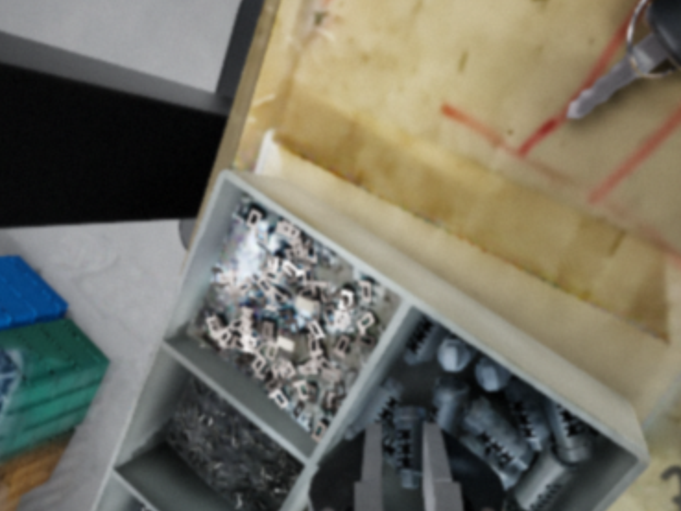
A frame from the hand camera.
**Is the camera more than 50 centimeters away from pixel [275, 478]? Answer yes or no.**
No

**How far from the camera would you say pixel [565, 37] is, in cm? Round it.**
16

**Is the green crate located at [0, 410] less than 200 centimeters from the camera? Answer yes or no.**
Yes

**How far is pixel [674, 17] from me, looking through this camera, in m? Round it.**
0.14

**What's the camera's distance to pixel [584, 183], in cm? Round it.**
16

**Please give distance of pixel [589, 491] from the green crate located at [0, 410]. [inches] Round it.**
62

